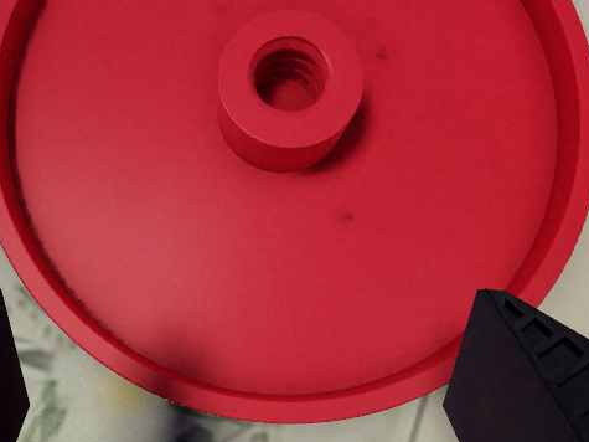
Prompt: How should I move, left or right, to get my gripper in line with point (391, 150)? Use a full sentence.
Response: Relative to my fingers, point (391, 150) is on my right.

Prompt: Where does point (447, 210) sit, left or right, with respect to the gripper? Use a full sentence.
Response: In this image, point (447, 210) sits on the gripper's right.

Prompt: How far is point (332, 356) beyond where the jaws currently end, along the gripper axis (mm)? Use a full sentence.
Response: Looking down the gripper's axis, the fingertips are behind point (332, 356) by 50 mm.

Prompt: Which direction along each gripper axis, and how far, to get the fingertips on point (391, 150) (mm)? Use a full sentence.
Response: The fingertips will meet point (391, 150) after a gripper-frame move of 54 mm to the right, 10 mm down and 94 mm forward.

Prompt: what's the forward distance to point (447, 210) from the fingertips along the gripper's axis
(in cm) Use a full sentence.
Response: The along-axis distance from the fingertips to point (447, 210) works out to 8.0 cm.

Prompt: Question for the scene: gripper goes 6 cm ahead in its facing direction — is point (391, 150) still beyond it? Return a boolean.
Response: True

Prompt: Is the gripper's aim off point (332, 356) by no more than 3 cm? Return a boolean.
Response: False

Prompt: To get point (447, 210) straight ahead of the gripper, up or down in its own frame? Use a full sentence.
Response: In gripper coordinates, the vertical direction toward point (447, 210) is down.

